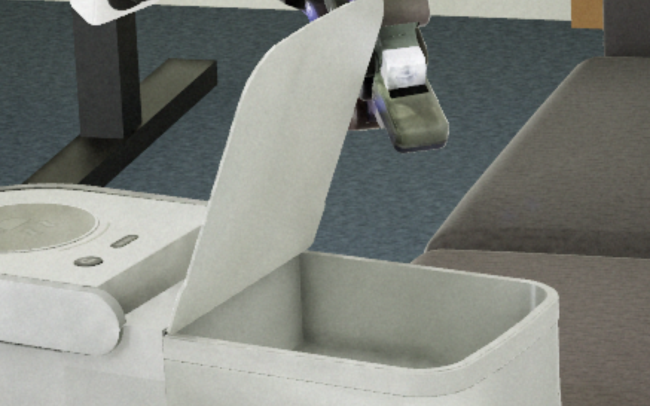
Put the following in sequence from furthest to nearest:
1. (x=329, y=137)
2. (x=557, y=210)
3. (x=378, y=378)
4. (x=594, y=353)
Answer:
(x=557, y=210) → (x=594, y=353) → (x=329, y=137) → (x=378, y=378)

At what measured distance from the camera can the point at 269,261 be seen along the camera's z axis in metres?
1.481

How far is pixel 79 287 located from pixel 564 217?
1.761 meters

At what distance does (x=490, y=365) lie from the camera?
1.397m

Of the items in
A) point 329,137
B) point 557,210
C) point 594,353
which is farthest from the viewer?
point 557,210

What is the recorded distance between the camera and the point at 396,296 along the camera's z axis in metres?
1.496

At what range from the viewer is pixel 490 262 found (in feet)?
10.104

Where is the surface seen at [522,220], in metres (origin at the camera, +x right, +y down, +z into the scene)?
(0.168, 0.015, 3.181)

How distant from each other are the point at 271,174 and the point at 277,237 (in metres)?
0.045

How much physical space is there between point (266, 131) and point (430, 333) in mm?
129

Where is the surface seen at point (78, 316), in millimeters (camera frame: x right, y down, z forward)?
(-95, 43, 1442)

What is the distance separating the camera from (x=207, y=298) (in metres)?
1.440

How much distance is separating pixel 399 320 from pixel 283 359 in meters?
0.106

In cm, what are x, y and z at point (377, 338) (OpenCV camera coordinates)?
(2.1, 5.4, 150.6)

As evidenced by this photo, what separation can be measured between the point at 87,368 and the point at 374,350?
0.412ft

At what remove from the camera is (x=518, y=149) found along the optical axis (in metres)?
3.367

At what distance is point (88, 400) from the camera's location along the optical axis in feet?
4.775

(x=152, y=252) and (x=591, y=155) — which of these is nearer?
(x=152, y=252)

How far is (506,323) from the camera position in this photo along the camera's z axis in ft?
4.838

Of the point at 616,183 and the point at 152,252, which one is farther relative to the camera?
the point at 616,183

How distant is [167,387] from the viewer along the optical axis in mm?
1435

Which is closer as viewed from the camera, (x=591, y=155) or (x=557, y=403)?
(x=557, y=403)

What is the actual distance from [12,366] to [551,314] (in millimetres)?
212
